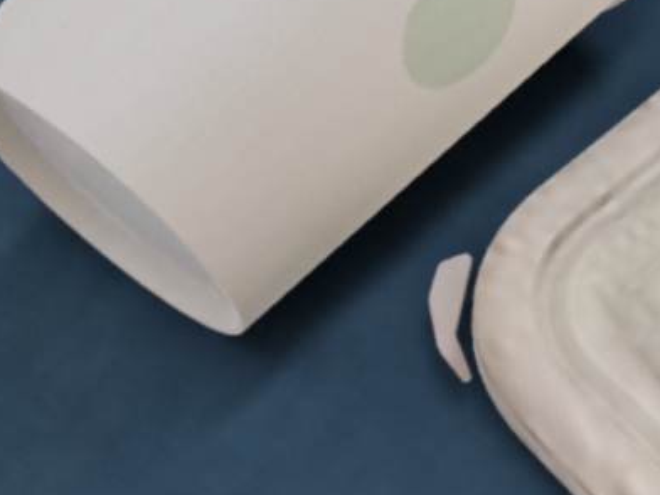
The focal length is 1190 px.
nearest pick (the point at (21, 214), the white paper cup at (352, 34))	the white paper cup at (352, 34)
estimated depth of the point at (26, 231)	21 centimetres
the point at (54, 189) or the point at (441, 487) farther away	the point at (54, 189)
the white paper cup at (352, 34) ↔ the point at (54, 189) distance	6 centimetres
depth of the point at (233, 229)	15 centimetres
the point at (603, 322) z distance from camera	17 centimetres
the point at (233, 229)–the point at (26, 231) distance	7 centimetres
